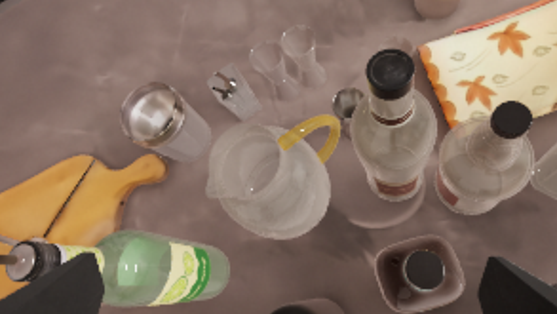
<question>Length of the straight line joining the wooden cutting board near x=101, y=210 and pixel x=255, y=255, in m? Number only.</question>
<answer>0.259</answer>
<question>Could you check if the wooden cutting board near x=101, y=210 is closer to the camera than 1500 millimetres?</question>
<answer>Yep.</answer>
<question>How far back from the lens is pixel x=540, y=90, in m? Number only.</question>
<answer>0.523</answer>
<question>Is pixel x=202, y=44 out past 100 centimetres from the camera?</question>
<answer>Nope.</answer>
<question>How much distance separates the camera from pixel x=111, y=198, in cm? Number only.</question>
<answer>65.1</answer>
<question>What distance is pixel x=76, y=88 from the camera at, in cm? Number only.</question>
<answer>75.3</answer>
